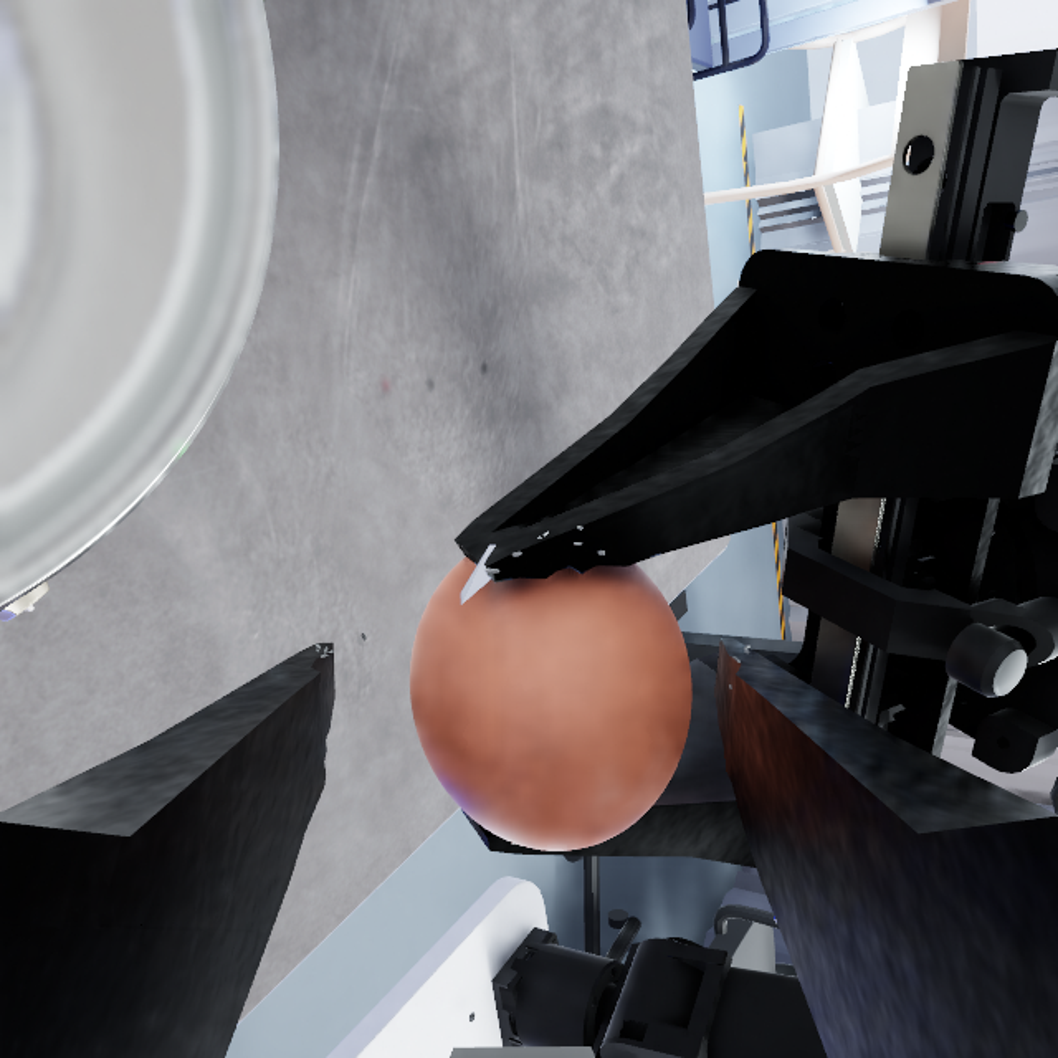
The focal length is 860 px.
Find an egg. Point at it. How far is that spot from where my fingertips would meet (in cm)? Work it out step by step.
Where the fingertips would meet: pixel (524, 678), depth ≈ 13.6 cm
Egg: pixel (602, 698), depth ≈ 10.3 cm
Forward = object depth - fingertip depth = 10.3 - 13.6 = -3.3 cm
Right of the fingertips ≈ 1.0 cm
Down from the fingertips ≈ -0.3 cm
Total distance = √(forward² + right² + down²) = √((-3.3)² + 1.0² + (-0.3)²) = 3.5 cm
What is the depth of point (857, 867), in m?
0.090
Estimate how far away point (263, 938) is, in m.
0.107
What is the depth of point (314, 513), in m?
0.397
